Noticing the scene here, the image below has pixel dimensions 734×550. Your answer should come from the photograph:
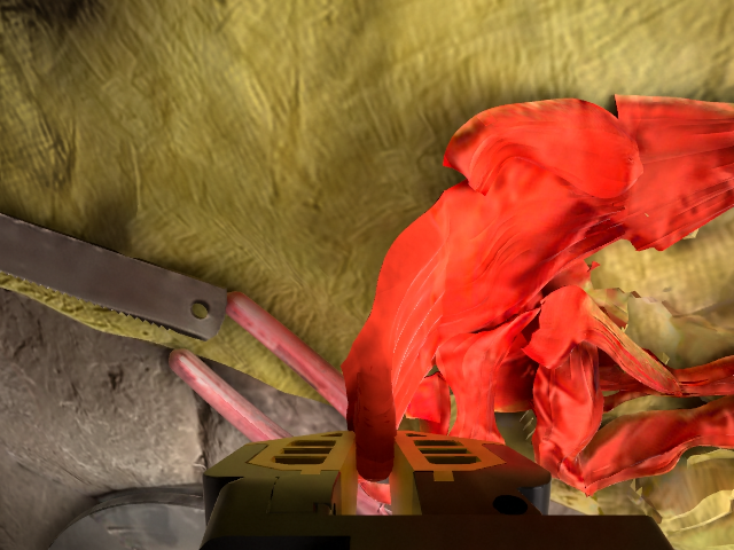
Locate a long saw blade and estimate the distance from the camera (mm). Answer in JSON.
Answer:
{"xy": [104, 267], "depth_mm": 301}

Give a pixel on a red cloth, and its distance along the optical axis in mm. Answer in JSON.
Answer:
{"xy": [500, 287], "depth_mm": 226}

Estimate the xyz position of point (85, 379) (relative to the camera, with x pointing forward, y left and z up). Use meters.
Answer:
(0.354, 0.147, -0.055)

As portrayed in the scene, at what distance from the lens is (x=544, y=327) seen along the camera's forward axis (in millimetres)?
226

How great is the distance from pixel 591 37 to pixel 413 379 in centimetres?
12.2

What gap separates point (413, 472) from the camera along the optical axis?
0.414 feet

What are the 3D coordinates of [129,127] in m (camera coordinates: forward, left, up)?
(0.273, 0.096, 0.059)

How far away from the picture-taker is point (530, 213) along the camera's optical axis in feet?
0.715

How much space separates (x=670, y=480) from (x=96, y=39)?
0.932 feet

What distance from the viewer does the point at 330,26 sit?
0.231 metres

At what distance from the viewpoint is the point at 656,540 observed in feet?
0.327

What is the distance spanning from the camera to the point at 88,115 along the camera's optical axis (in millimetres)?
277

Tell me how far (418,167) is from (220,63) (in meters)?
0.081

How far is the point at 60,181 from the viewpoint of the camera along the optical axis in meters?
0.296

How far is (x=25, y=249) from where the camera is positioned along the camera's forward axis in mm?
306

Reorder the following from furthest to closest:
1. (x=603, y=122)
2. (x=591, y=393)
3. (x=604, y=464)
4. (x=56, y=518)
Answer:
1. (x=56, y=518)
2. (x=604, y=464)
3. (x=591, y=393)
4. (x=603, y=122)

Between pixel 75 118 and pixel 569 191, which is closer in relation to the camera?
pixel 569 191

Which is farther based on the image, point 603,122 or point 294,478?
point 603,122

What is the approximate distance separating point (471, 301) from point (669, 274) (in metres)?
0.071

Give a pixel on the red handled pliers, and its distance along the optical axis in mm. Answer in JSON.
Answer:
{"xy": [266, 335], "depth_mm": 298}
